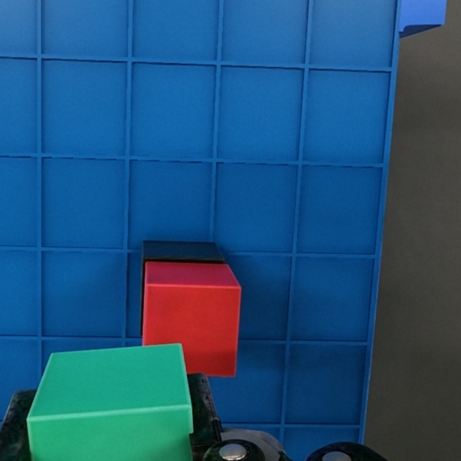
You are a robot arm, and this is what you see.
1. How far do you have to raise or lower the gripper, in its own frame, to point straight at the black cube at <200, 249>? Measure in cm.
Shift 2.0 cm up.
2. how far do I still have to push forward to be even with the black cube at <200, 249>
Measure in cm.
About 11.3 cm, forward only.
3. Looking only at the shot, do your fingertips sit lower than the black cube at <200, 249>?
Yes.
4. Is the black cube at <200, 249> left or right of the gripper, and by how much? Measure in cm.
Probably 3.3 cm right.
